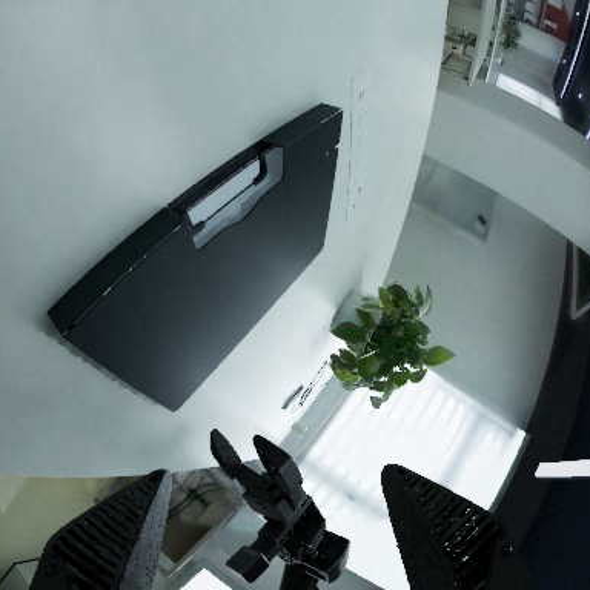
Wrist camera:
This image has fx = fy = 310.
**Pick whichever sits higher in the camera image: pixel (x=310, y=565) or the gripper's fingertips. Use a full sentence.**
In the camera image, the gripper's fingertips appear higher than pixel (x=310, y=565).

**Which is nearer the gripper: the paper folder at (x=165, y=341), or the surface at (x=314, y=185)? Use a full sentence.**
The hand is nearer to either the paper folder at (x=165, y=341) or the surface at (x=314, y=185), and that one is the paper folder at (x=165, y=341).

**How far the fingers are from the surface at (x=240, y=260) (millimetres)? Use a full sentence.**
The Euclidean distance from the gripper fingertips to the surface at (x=240, y=260) is 200 millimeters.

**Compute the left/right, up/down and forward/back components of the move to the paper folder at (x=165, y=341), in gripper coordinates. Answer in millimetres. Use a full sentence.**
The fingertips will meet the paper folder at (x=165, y=341) after a gripper-frame move of 86 millimeters to the left, 30 millimeters down and 142 millimeters forward.

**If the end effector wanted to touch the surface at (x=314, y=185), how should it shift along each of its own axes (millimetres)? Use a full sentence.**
In the end effector's frame, the offset from the fingertips to the surface at (x=314, y=185) is 55 millimeters to the right, 95 millimeters up and 266 millimeters forward.

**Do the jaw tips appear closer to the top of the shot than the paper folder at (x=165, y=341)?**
No.

